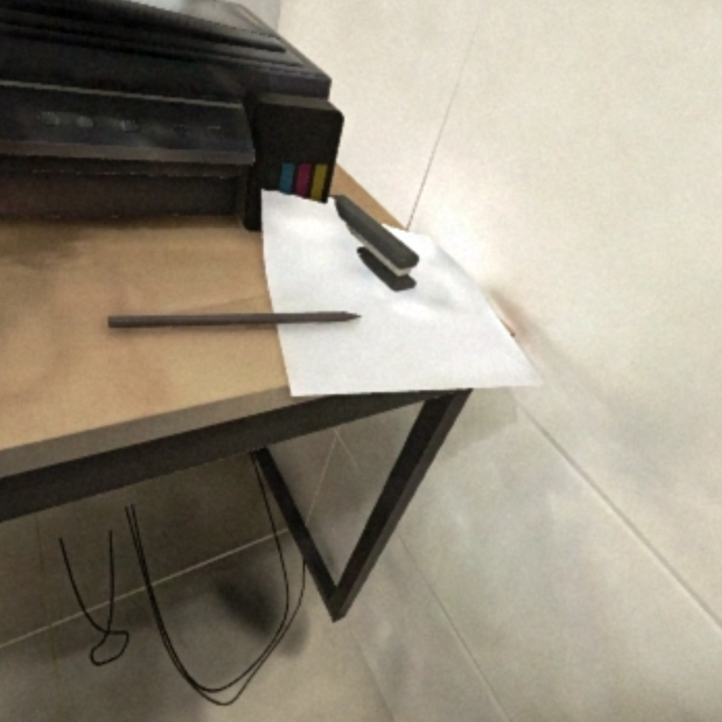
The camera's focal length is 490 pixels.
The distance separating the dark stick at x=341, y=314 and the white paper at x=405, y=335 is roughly 5.7 cm.
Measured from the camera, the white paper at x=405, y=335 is 40.2 cm away.
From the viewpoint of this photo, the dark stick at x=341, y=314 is 38.5 cm away.
